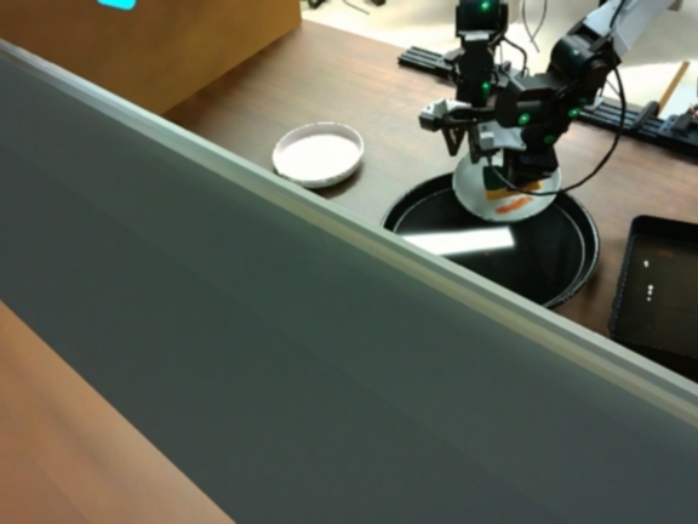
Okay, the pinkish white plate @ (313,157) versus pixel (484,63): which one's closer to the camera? pixel (484,63)
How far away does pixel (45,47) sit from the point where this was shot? 128 centimeters
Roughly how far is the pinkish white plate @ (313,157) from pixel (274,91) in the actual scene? 30 centimeters
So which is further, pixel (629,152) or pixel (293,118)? pixel (293,118)
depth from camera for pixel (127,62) 144 centimeters
